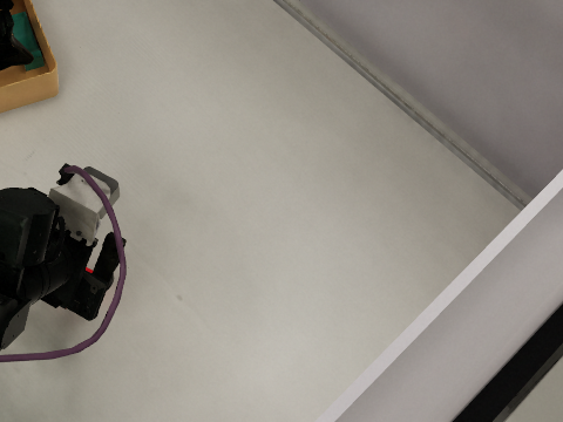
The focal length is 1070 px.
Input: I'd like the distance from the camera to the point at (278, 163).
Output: about 1.38 metres
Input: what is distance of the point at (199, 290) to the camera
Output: about 1.30 metres
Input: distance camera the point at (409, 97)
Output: about 1.44 metres
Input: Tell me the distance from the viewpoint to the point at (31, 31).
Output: about 1.43 metres
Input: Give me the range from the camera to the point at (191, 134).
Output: about 1.39 metres
